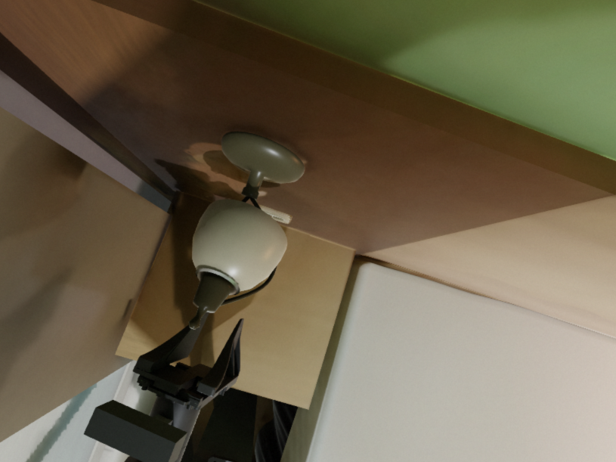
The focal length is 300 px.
the point at (463, 384)-the wall lamp mount at pixel (281, 162) closer to camera	The wall lamp mount at pixel (281, 162).
the white wall lamp shade at pixel (235, 256) depth (from camera)	32.2 centimeters.
est. distance the white wall lamp shade at pixel (235, 256) to the point at (463, 384)	78.9 centimeters.
farther from lens, the point at (168, 367) or the point at (372, 344)	The point at (372, 344).
depth order the point at (566, 324) vs the point at (248, 409) - farther	The point at (248, 409).
sensor-to-point at (363, 320) distance	80.0 centimeters.
the point at (236, 409) range from camera	102.8 centimeters.
estimated 3D distance, the wall lamp mount at pixel (281, 162) to the point at (168, 367)	29.8 centimeters.
